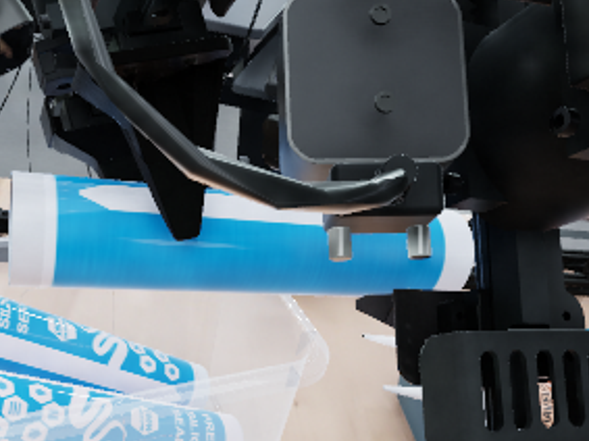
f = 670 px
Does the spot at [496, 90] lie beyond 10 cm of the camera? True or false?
True
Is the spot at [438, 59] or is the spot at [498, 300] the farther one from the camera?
spot at [498, 300]
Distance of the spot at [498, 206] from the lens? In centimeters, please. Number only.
18.4
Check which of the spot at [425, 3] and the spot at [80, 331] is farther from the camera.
spot at [80, 331]
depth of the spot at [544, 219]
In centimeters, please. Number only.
18.3
